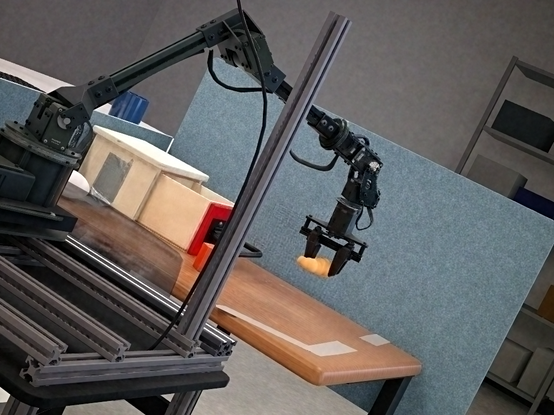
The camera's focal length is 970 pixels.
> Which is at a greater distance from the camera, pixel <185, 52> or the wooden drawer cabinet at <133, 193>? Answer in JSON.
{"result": "wooden drawer cabinet at <133, 193>"}
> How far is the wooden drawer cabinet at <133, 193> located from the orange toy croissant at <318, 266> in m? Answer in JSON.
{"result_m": 0.33}
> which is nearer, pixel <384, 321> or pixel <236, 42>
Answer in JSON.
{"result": "pixel <236, 42>"}
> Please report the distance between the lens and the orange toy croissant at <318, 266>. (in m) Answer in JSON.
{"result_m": 1.39}
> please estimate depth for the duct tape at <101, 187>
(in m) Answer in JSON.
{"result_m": 1.55}
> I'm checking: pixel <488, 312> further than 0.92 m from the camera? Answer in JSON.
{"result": true}
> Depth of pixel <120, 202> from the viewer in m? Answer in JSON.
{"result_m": 1.53}
